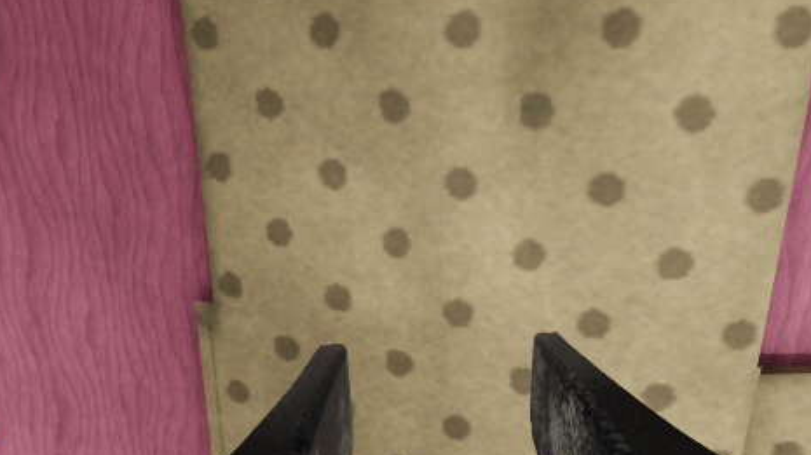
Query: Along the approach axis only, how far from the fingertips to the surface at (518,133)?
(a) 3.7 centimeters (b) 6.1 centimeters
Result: b
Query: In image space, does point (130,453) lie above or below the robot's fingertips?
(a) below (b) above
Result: a
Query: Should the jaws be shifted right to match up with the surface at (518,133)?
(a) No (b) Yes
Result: b
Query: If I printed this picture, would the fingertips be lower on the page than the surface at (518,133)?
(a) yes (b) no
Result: a
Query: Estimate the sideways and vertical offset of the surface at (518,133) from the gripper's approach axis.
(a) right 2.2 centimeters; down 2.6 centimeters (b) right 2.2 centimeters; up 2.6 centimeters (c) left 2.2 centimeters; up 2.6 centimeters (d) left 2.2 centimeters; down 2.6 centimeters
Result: b
